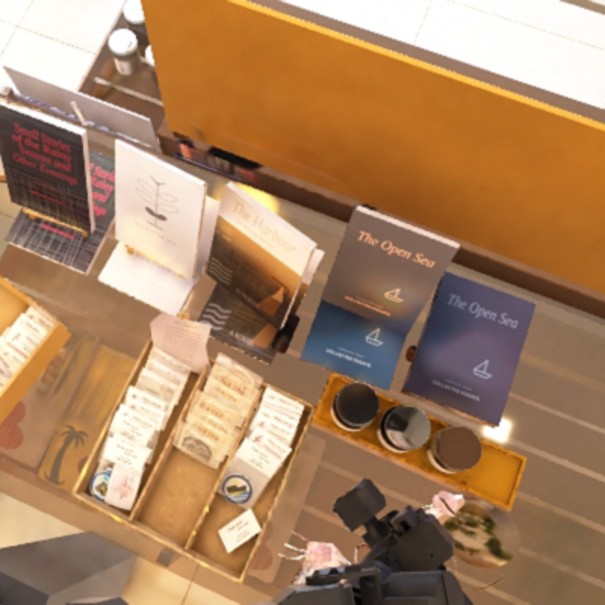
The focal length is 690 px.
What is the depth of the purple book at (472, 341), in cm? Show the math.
Physical size ≈ 20.6 cm
Edge pixels: (449, 411), (491, 287)
Apparent size = √((491 - 449)² + (411 - 287)²) = 131 px
Depth = focal length · physical size / apparent size = 690 · 20.6 / 131 = 108.5 cm
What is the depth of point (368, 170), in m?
0.975
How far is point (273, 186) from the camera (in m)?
1.165
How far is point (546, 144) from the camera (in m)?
0.763
